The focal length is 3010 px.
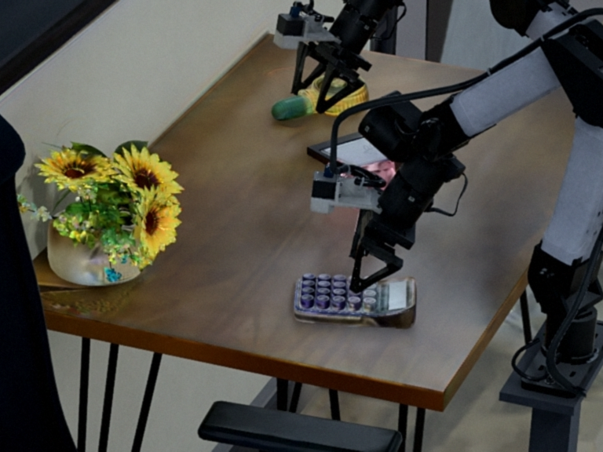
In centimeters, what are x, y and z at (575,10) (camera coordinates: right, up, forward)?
(38.0, 29.9, 417.9)

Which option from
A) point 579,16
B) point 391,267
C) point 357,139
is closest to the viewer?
point 579,16

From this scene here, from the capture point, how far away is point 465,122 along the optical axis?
3694 millimetres

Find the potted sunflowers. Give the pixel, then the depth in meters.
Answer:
(96, 256), 3.879 meters

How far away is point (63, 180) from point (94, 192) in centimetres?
6.5

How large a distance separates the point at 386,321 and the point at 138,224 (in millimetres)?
339

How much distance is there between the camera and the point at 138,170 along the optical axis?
153.51 inches

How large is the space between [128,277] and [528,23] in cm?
70.3

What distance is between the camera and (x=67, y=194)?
3939mm

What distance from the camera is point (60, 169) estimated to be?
12.734 ft

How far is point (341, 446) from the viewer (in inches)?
147.89

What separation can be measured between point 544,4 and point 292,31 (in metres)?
0.393

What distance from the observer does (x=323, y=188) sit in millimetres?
3798

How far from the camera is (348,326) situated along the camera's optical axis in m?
3.835

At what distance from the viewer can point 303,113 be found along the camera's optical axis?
14.484 ft

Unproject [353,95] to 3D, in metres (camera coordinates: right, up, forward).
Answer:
(0.077, 0.192, 4.414)

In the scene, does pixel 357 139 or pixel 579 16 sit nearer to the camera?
pixel 579 16

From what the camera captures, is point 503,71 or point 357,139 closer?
point 503,71
